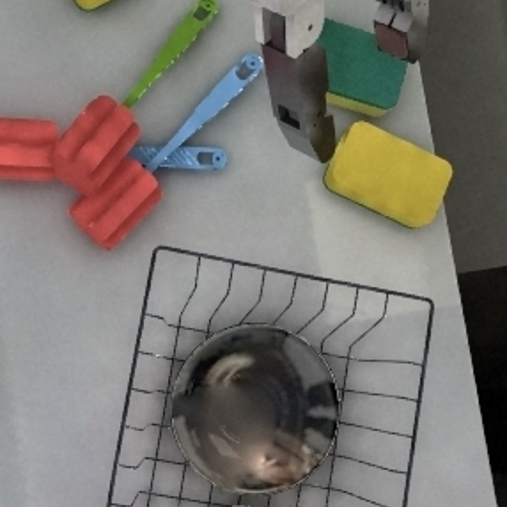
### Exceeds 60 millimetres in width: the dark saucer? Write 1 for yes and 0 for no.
1

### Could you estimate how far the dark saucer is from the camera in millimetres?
703

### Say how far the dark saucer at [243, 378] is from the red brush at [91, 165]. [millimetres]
239

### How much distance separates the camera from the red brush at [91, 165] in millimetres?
641

